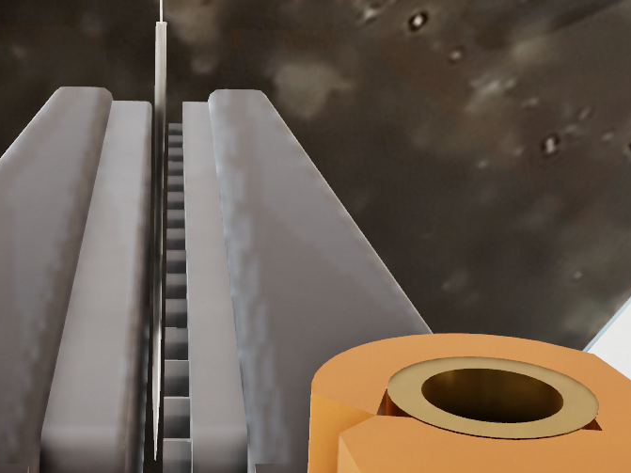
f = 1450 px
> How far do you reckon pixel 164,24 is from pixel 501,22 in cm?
7 cm
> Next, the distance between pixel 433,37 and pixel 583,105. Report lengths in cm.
2 cm
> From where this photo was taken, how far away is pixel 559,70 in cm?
17 cm
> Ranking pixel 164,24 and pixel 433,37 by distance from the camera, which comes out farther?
pixel 433,37
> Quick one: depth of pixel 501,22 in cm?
17 cm
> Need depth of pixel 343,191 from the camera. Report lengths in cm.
17 cm
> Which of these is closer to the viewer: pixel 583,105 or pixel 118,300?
pixel 118,300
